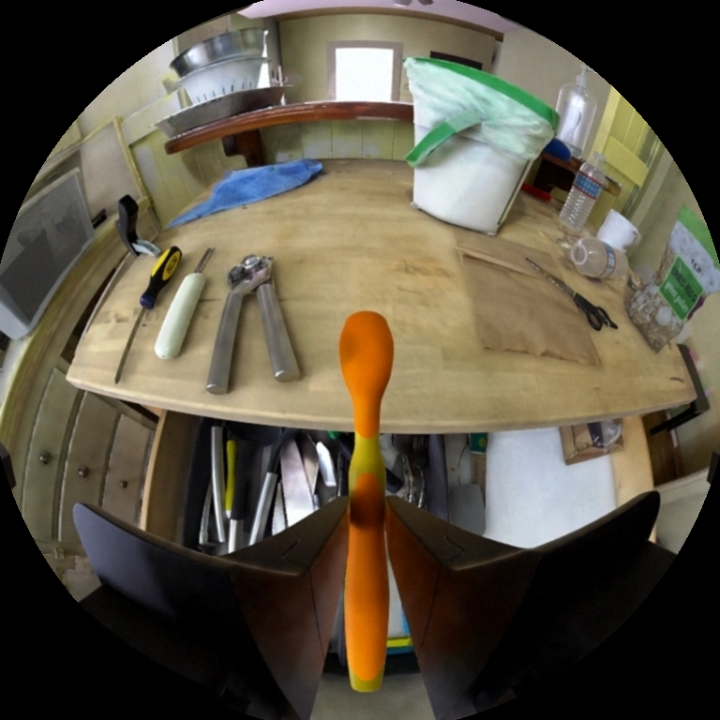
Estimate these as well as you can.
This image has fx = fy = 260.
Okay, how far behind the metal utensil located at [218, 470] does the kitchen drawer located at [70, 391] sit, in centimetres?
7.1
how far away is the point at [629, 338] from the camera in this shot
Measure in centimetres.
22.3
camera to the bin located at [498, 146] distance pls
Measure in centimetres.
19.0
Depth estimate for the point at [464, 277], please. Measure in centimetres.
25.7
